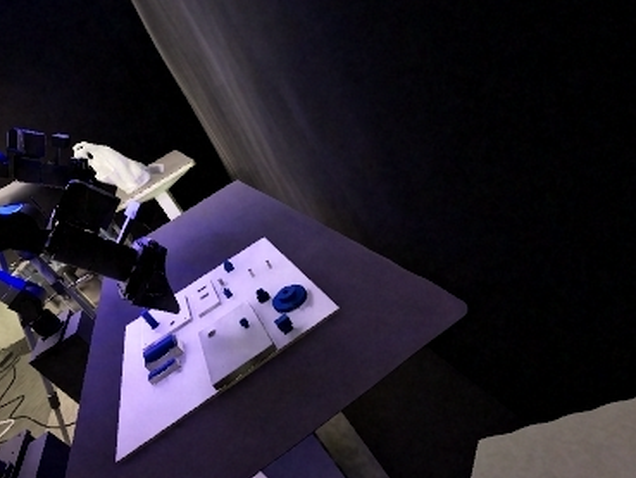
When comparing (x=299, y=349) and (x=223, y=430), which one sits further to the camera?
(x=299, y=349)

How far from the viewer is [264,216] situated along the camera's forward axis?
100.6cm

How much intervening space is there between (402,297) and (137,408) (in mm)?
447

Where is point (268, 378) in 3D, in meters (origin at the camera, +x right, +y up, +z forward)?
(-0.071, -0.197, 0.490)

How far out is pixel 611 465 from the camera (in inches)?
17.27

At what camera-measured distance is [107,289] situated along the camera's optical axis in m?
1.062

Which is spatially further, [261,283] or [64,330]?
[64,330]

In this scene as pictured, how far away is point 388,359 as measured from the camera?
17.37 inches

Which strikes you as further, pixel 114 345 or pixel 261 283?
pixel 114 345

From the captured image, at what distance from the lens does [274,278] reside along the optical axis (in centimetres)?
69.4

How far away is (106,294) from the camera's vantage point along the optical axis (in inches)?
40.62

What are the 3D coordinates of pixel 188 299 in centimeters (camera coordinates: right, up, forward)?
(-28.7, -13.6, 77.0)

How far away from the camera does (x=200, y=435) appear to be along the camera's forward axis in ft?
1.479

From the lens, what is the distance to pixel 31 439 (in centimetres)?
59.4

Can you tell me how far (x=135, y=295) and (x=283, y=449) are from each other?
0.317m

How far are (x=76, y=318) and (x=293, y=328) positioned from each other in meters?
0.795

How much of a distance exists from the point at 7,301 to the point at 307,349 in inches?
33.11
